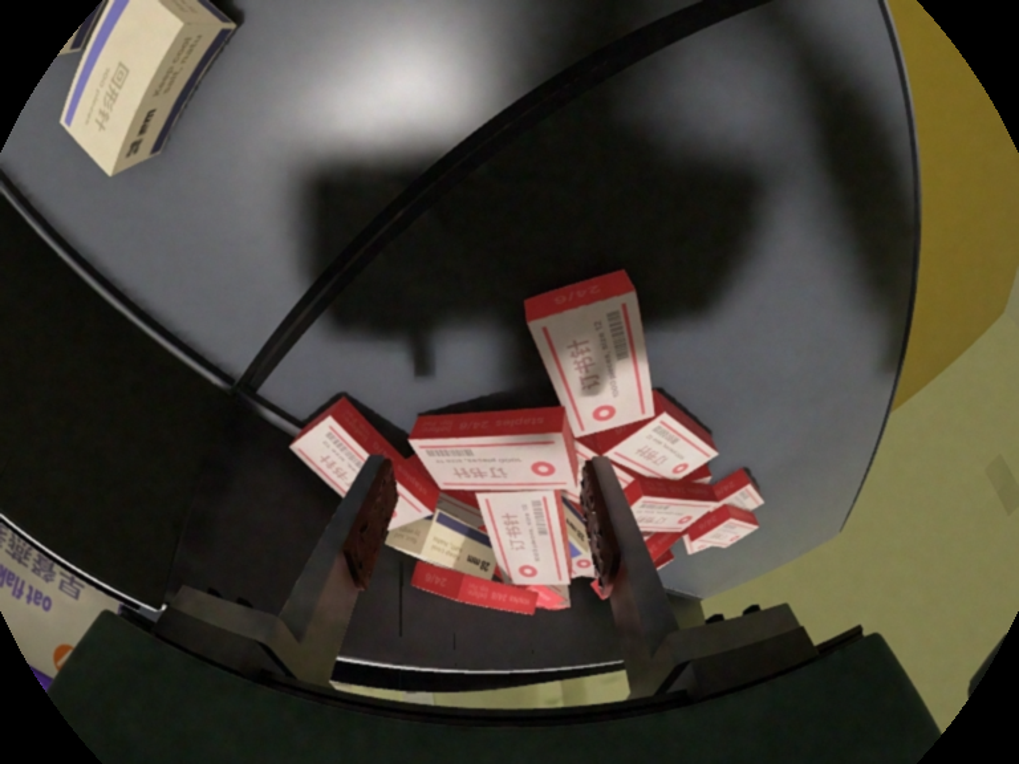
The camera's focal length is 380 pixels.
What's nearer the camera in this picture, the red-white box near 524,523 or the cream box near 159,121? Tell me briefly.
That would be the cream box.
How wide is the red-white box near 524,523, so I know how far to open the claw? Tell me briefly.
I'd say 0.040 metres.
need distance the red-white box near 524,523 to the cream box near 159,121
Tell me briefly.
0.220 metres
